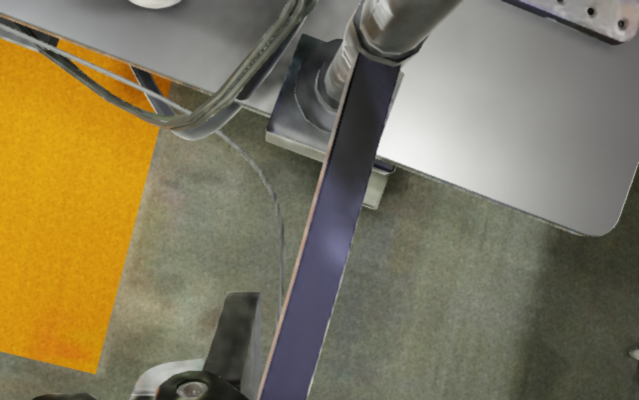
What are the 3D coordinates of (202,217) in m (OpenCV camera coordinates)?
(-0.227, 0.034, 1.345)

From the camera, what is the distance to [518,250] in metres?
1.408

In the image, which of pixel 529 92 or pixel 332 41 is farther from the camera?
pixel 529 92

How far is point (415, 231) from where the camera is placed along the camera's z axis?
4.551 ft

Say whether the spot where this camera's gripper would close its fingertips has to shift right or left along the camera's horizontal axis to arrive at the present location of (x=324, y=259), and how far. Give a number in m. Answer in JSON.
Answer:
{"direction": "left", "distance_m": 0.027}

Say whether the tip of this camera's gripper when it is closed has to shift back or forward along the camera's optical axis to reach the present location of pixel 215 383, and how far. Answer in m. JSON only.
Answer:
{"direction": "back", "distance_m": 0.058}

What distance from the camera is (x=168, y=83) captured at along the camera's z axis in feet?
4.393

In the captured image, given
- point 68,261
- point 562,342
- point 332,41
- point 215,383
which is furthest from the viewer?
point 562,342

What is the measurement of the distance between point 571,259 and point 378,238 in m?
0.401

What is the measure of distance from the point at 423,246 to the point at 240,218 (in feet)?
1.209

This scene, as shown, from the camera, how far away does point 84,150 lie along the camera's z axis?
132.2cm

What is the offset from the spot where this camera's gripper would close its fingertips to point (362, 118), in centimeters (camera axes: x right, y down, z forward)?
(-1.0, -6.3, 14.9)

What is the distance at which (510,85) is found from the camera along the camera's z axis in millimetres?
521

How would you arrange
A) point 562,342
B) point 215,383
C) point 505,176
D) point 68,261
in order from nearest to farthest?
point 215,383, point 505,176, point 68,261, point 562,342

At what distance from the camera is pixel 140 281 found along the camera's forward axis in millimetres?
1332

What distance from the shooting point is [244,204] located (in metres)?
1.353

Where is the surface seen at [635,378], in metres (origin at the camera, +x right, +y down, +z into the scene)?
(0.650, 0.366, 1.432)

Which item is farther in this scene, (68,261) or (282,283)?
(68,261)

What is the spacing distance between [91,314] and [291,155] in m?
0.486

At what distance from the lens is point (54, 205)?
4.317 ft

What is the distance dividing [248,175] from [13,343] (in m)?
0.540

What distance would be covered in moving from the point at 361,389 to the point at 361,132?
1132 mm

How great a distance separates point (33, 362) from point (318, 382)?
0.541 meters

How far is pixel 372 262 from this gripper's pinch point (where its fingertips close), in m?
1.215

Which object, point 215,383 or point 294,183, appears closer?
point 215,383

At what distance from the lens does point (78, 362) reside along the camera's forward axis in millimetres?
1318

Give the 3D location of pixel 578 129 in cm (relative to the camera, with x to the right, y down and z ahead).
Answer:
(19.6, -5.3, 52.6)
